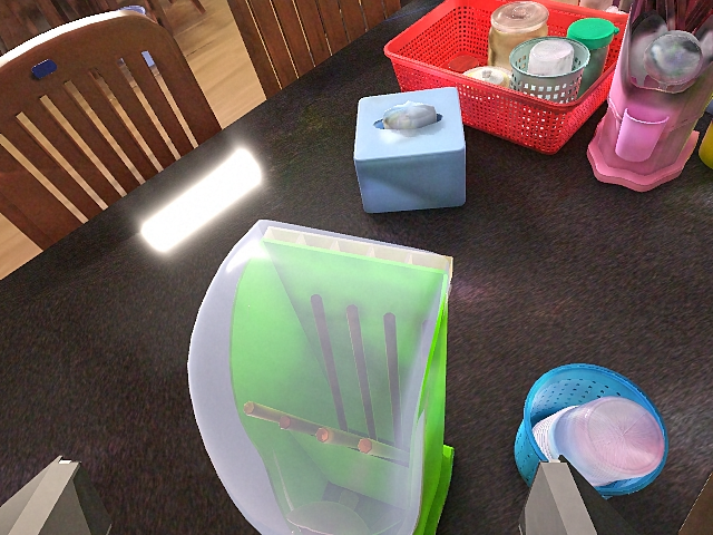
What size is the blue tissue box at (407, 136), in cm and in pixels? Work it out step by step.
Real size ≈ 15.9 cm
Endpoints: (402, 92), (416, 209)
Size in the image = sqrt((416 - 402)^2 + (209 - 92)^2) = 118 px
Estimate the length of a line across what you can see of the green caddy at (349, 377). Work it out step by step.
Real size ≈ 12.1 cm
Endpoints: (188, 377), (445, 377)
Size in the image = 445 - 188 = 257 px
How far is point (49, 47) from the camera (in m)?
0.695
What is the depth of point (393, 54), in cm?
68.2
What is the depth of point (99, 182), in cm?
80.9
